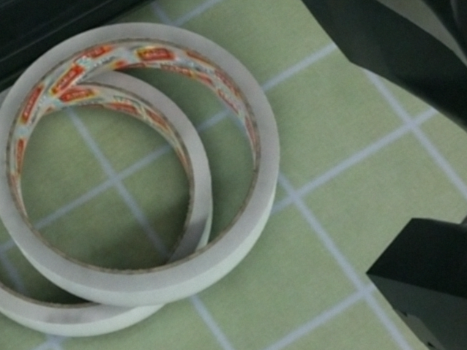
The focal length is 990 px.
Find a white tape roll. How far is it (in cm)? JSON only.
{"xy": [249, 224], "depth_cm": 29.7}
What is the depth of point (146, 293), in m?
0.296
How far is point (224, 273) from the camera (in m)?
0.309
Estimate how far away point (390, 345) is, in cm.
31.6
